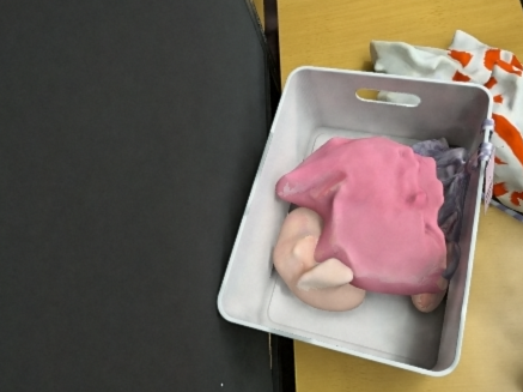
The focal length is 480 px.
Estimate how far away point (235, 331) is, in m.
0.662
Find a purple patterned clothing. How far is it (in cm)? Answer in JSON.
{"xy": [449, 167], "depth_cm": 66.1}
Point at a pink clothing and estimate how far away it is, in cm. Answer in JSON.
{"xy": [370, 179], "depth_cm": 63.5}
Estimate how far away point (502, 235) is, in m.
0.718
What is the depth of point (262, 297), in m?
0.740
